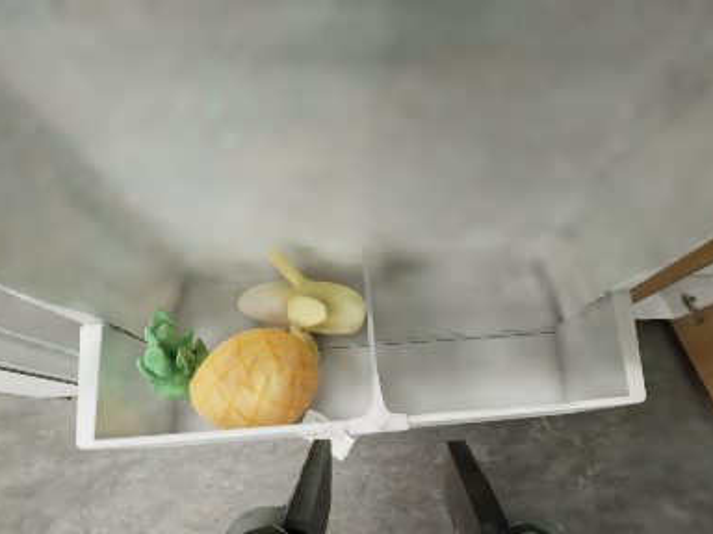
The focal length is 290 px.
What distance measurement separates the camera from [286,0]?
14.1 centimetres

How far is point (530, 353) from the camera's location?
11.43 inches

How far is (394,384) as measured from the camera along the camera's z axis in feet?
0.933

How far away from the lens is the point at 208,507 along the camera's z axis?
3.113 ft

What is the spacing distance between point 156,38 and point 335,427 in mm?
243

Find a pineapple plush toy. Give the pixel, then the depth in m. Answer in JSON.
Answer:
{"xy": [244, 386], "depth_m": 0.215}

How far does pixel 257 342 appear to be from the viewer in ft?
0.771

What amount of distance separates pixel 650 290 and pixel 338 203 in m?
1.080

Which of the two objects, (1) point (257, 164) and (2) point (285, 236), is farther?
(2) point (285, 236)

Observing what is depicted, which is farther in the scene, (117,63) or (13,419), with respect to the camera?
(13,419)

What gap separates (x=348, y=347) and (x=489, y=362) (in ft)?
0.483

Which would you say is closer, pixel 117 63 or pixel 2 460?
pixel 117 63

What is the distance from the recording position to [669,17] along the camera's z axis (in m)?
0.144

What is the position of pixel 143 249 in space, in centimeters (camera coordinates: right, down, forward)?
(-19.9, -1.6, 28.9)

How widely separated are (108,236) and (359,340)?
23.8cm

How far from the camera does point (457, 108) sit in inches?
7.27

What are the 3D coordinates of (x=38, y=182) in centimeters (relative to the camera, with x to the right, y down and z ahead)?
(-20.6, -5.5, 20.5)

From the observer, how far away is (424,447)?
986 millimetres

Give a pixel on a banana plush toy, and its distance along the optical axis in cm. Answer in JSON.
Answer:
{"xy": [329, 306], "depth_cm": 27.9}
